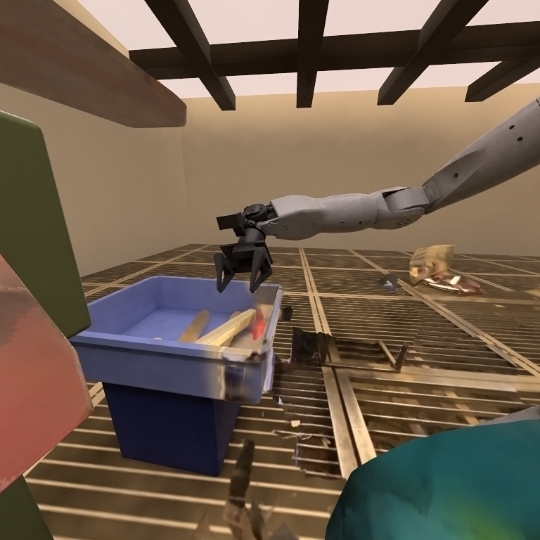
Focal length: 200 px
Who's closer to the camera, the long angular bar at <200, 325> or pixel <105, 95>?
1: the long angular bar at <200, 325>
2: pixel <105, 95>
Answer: 2
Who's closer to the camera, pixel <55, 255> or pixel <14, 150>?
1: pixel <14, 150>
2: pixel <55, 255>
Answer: 1
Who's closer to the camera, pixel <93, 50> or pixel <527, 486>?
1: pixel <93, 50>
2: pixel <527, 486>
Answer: 1
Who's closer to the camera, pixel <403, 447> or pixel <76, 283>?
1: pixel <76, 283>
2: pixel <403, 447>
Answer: 2
